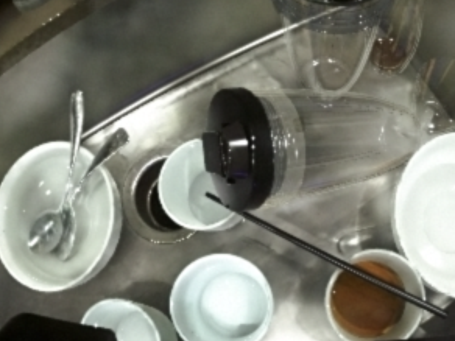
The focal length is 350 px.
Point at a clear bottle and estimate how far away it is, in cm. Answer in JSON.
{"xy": [331, 122], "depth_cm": 25.9}
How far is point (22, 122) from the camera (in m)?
0.342
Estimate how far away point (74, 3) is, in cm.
24.5
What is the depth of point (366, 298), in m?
0.310
